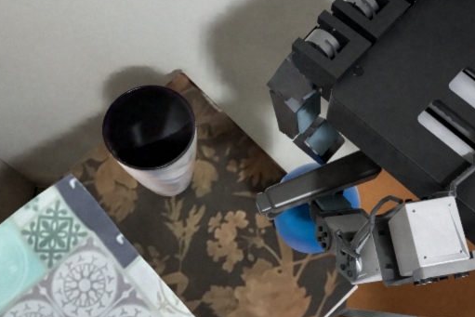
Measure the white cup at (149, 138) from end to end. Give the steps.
Physical size: about 11.0 cm
Endpoints: (149, 84), (149, 189)
Apparent size = 189 - 84 = 105 px
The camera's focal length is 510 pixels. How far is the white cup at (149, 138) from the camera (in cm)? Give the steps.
Distance = focal length * physical size / apparent size = 510 * 11.0 / 105 = 53.4 cm
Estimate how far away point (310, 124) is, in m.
0.372
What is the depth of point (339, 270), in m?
0.314
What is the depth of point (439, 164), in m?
0.250
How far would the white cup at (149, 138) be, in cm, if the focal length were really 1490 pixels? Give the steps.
Distance = focal length * physical size / apparent size = 1490 * 11.0 / 105 = 156.1 cm
